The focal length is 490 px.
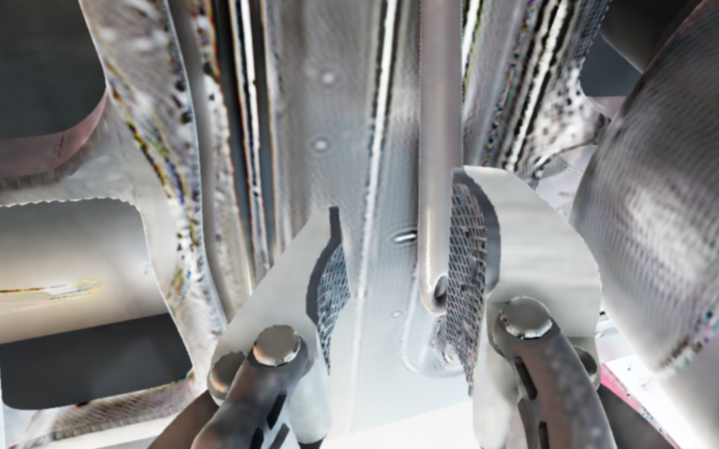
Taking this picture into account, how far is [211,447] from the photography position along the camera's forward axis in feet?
0.218

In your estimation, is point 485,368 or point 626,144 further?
point 626,144

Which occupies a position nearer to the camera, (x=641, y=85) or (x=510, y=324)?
(x=510, y=324)

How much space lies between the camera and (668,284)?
14.1 centimetres

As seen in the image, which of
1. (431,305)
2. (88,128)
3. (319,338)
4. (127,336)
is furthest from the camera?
(127,336)

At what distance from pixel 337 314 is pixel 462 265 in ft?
0.112

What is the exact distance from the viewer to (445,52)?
0.138 m

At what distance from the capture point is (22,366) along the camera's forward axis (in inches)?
12.45

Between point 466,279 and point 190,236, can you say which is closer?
point 466,279

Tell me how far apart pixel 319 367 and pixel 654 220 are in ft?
0.366

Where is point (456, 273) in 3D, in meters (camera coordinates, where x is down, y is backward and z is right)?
(0.011, -0.114, 0.023)

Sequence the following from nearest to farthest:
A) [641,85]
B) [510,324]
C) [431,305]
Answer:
[510,324]
[641,85]
[431,305]

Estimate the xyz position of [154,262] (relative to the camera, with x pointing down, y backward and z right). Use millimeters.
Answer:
(12, -161, -66)

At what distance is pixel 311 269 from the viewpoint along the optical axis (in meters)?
0.107

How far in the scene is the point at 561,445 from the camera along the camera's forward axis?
0.064 meters

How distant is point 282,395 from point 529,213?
0.173ft

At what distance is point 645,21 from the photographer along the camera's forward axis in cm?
25.2

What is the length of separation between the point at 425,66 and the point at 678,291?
9.7 cm

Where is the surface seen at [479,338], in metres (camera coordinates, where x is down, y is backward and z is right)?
(0.023, -0.098, 0.024)

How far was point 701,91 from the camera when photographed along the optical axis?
13.2 cm

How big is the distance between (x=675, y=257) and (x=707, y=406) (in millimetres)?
42

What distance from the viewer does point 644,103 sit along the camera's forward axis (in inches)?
5.83

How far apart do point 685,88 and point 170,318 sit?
32.7 cm
